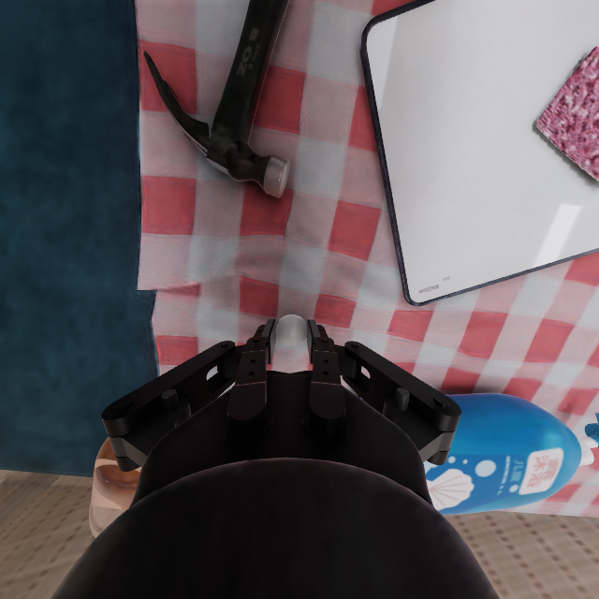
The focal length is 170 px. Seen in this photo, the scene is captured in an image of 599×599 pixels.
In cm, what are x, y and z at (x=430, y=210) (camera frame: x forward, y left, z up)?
(15.7, -11.8, 8.1)

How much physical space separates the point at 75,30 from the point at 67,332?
0.811ft

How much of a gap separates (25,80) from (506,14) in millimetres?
358

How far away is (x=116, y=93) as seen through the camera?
0.438 ft

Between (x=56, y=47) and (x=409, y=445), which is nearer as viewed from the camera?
(x=409, y=445)

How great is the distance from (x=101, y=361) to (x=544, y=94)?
0.474 metres

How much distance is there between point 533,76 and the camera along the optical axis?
135mm

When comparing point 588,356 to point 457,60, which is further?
point 588,356

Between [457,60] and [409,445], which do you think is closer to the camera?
[409,445]

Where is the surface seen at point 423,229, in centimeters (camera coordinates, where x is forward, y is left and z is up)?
(16.1, -11.5, 6.5)

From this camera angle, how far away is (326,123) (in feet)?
0.466

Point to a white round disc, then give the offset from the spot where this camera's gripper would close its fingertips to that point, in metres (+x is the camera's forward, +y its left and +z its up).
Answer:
(292, 326), offset (-0.002, -0.001, 0.006)

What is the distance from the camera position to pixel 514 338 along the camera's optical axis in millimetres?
198

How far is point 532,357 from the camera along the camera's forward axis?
205 millimetres

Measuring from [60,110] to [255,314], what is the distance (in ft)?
0.722

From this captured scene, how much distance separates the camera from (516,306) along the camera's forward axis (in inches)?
7.39

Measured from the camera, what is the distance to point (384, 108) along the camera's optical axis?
13.7 cm

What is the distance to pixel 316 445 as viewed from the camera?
0.053 m
